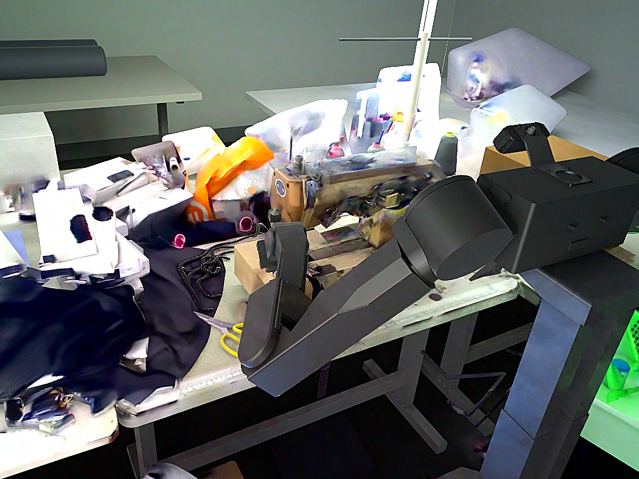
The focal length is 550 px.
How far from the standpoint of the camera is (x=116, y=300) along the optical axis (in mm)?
1208

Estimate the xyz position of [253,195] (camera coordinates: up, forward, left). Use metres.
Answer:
(0.145, 1.804, 0.217)

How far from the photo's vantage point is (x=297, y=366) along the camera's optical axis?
0.863 meters

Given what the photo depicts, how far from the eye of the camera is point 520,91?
256.6cm

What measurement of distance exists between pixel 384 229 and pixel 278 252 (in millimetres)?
387

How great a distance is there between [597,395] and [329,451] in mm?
853

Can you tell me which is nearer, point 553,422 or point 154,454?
point 553,422

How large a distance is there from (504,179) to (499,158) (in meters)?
1.014

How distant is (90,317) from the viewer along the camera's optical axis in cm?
115.2

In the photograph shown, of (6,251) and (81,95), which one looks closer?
(6,251)

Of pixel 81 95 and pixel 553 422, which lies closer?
pixel 553 422

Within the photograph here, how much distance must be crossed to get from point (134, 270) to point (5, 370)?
34.0 centimetres

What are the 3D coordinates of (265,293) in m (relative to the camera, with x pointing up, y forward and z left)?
(-0.095, 0.959, 0.095)

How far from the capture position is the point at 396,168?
1334 millimetres

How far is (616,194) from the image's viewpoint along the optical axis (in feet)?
2.735

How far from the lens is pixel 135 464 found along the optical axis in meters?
1.775

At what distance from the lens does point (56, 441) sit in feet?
3.315

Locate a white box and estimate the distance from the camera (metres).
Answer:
(65, 226), 1.247 metres
